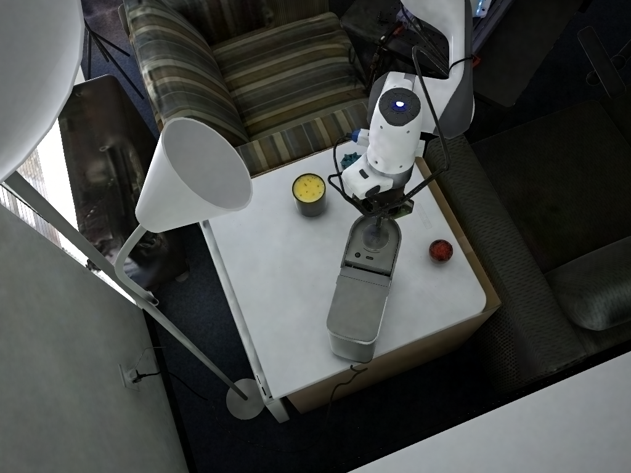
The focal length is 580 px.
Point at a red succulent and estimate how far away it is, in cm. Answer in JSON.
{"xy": [442, 251], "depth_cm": 147.8}
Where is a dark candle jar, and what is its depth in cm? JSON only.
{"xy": [314, 196], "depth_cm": 152.3}
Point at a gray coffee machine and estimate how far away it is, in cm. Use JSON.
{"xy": [377, 247], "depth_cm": 123.8}
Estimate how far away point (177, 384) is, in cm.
213.4
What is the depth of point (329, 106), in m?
2.01
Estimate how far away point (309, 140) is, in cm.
175.2
